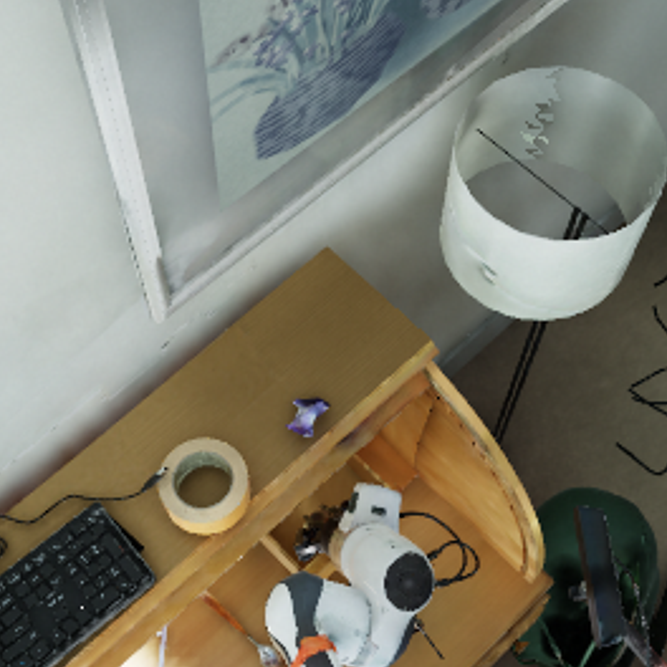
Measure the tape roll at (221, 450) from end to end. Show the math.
Real span ≈ 12.3 cm
Opposite edges: (184, 443), (226, 527)
Apparent span = √((226 − 184)² + (527 − 443)²) = 94 px
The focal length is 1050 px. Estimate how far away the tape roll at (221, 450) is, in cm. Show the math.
Depth = focal length × real span / apparent span = 1050 × 12.3 / 94 = 137.4 cm
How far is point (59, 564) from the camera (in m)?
1.359
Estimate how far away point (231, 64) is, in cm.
110.2
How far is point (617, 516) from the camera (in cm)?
222.4
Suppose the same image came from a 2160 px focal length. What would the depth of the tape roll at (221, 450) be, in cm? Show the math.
Depth = focal length × real span / apparent span = 2160 × 12.3 / 94 = 282.6 cm
